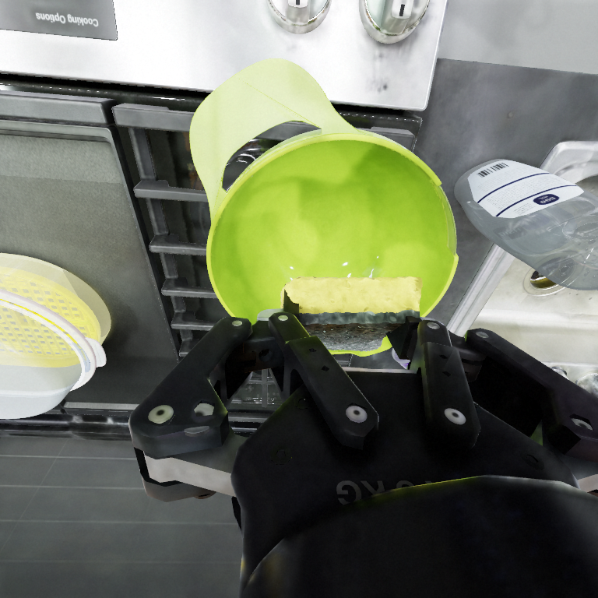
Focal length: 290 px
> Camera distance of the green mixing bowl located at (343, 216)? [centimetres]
Close to 27.8 centimetres.
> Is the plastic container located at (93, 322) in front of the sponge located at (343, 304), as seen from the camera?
No.
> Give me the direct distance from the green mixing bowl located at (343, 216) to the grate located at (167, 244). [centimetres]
The distance is about 18.7 centimetres.
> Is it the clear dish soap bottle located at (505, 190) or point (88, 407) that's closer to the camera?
The clear dish soap bottle located at (505, 190), I think.
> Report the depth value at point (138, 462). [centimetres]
7.6 centimetres.
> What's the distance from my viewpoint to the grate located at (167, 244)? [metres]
It's 0.308 metres away.
